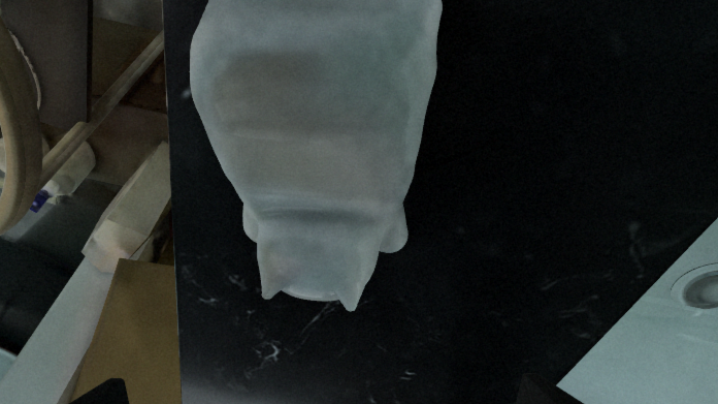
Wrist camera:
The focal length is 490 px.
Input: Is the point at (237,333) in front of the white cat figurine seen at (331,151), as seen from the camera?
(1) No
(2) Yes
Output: (1) No
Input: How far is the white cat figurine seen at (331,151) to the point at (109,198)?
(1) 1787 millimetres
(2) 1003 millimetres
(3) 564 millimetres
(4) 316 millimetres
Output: (2) 1003 millimetres
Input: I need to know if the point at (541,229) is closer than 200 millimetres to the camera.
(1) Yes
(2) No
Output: (2) No
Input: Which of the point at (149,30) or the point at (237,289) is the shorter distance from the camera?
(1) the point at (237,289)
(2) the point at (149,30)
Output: (1) the point at (237,289)
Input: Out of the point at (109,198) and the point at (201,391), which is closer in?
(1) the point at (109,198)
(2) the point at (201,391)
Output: (2) the point at (201,391)
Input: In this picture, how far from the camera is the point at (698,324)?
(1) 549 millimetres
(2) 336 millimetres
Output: (1) 549 millimetres
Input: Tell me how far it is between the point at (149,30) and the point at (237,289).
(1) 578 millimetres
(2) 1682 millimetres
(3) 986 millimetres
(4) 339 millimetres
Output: (3) 986 millimetres
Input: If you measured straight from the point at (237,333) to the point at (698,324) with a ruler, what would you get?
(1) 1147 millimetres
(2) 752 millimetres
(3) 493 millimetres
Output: (3) 493 millimetres
